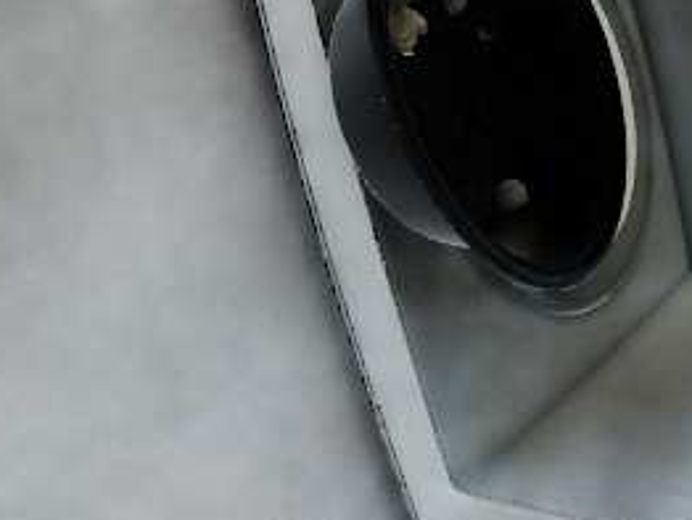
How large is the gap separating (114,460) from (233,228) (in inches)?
4.39

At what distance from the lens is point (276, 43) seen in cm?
25.7

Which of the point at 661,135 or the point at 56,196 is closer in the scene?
the point at 56,196

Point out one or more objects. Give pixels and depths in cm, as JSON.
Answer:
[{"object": "black bowl", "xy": [529, 98], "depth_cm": 30.4}]

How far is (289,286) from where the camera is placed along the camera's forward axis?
0.28 meters

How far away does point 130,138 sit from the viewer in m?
0.24

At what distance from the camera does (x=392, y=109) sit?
0.17 meters

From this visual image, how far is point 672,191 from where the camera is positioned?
0.44 meters

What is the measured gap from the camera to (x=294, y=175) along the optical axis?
287 millimetres

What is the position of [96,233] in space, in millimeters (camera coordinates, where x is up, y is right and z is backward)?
(12, -101, -226)

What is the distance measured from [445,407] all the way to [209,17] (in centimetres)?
21.2

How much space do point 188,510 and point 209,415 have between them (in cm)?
4.3

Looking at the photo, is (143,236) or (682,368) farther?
(682,368)

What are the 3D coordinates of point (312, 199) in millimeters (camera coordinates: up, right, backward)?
(27, -15, -267)

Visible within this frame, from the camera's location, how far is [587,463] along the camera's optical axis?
240mm

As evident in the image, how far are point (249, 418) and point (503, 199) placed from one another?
15.7cm

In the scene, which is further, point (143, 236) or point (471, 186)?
point (471, 186)

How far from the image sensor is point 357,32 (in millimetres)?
198
